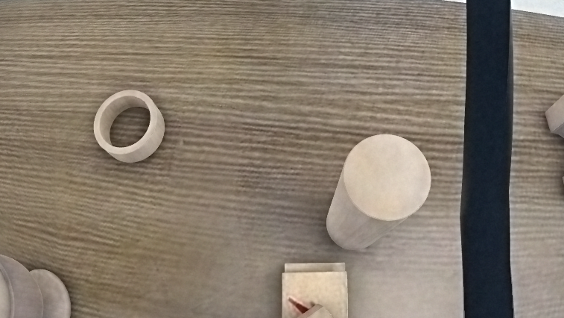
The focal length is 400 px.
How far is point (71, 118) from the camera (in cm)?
23.6
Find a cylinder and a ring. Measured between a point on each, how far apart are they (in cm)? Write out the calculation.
Cylinder: pixel (393, 179), depth ≈ 12.8 cm
Ring: pixel (102, 137), depth ≈ 21.4 cm
Gap in the image plane ≈ 14.6 cm
Depth gap = 21.4 - 12.8 = 8.6 cm
Distance = √(gap in the image plane² + depth gap²) = √(14.6² + 8.6²) = 16.9 cm
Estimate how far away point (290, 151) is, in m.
0.23
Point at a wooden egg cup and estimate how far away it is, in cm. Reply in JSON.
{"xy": [38, 316], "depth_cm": 14.8}
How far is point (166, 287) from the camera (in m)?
0.19
